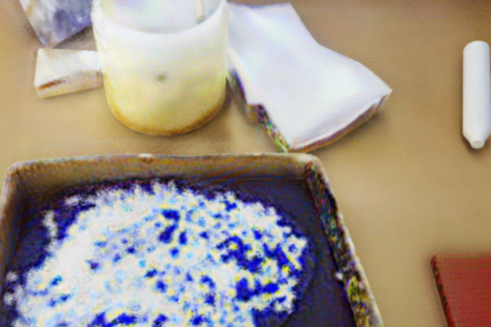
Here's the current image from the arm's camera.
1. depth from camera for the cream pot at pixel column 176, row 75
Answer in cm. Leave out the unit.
28.7
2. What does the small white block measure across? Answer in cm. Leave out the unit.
3.8
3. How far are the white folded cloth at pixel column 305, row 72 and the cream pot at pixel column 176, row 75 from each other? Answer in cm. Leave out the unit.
8.0
